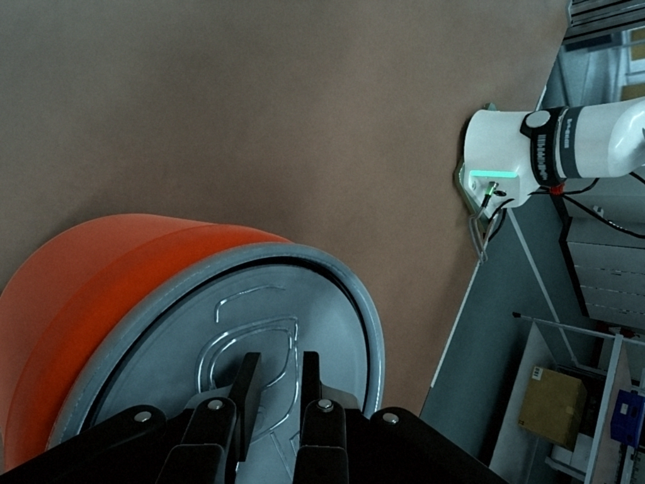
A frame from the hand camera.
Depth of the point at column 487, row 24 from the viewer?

712 millimeters

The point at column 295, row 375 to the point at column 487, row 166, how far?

592 millimeters

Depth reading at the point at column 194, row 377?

145 millimeters

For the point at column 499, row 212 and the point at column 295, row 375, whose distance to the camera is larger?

The point at column 499, row 212

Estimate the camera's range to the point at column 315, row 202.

455 millimeters

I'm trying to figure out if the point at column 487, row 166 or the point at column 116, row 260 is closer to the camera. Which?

The point at column 116, row 260

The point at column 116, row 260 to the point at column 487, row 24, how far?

802 millimeters

